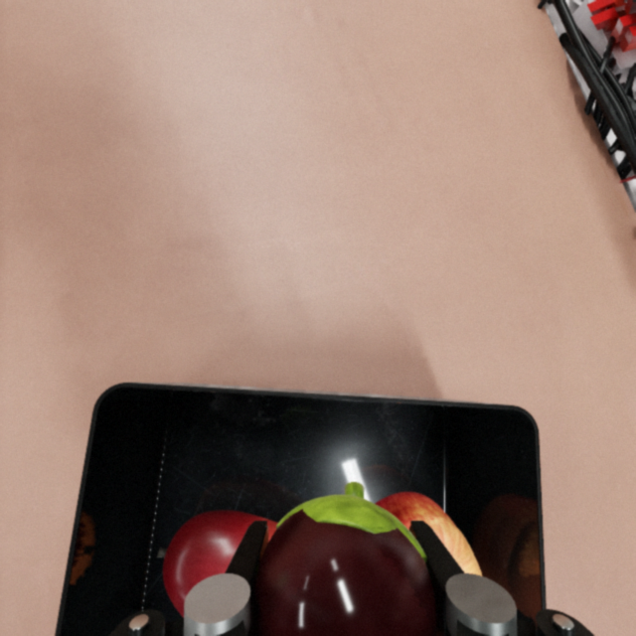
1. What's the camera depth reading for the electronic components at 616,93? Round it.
13 inches
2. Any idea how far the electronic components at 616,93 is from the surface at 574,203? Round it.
4 inches
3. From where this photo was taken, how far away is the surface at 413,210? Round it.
12 inches
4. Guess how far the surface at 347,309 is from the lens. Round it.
11 inches
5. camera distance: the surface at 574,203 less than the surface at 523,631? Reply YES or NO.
NO
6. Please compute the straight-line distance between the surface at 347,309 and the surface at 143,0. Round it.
14 inches
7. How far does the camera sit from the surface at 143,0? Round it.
12 inches
